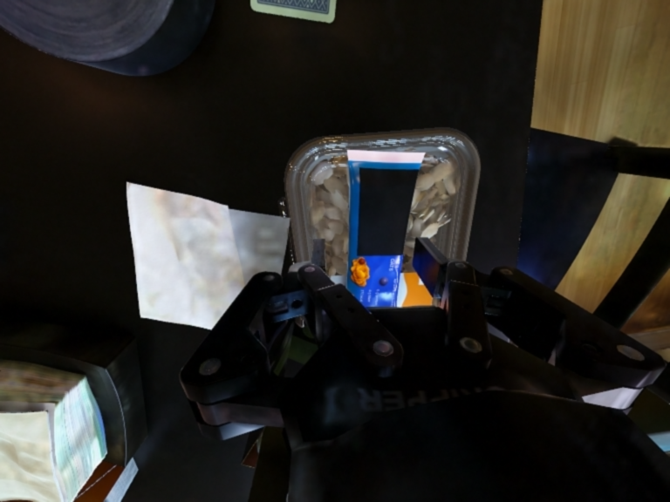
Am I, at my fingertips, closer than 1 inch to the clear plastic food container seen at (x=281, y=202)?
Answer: Nope
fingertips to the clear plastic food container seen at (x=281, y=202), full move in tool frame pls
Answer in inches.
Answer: Left: 2.4 inches, up: 0.9 inches and forward: 1.4 inches
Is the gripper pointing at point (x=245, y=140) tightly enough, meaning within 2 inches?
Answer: Nope
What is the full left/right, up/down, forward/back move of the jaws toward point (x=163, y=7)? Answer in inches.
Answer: Left: 5.0 inches, up: 5.5 inches and forward: 2.2 inches
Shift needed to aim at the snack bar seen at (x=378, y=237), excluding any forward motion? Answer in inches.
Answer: Right: 0.4 inches and up: 0.0 inches
